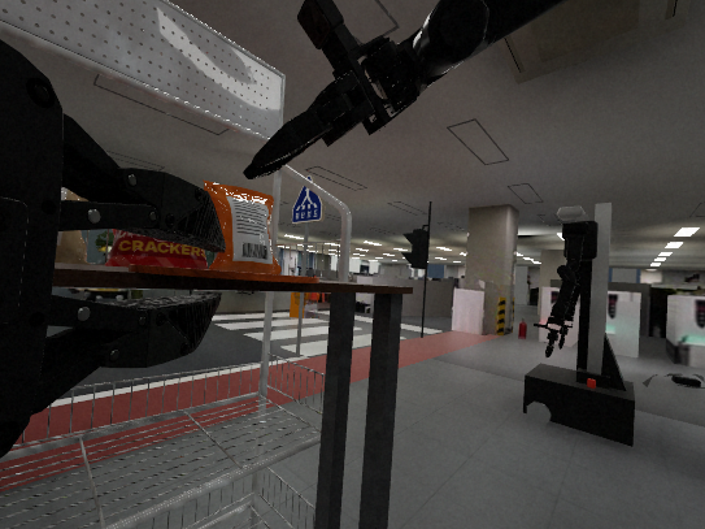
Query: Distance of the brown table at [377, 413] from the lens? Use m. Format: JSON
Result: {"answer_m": 0.422}
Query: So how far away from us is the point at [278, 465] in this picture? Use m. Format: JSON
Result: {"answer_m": 1.400}
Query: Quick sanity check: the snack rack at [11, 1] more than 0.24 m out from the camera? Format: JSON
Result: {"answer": true}
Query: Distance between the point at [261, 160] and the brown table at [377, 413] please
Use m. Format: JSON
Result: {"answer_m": 0.362}
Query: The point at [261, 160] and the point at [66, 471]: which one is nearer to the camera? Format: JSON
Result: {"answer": "point at [261, 160]"}
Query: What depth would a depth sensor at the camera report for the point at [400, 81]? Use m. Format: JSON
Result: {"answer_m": 0.435}
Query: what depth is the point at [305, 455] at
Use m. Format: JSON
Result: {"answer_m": 1.502}
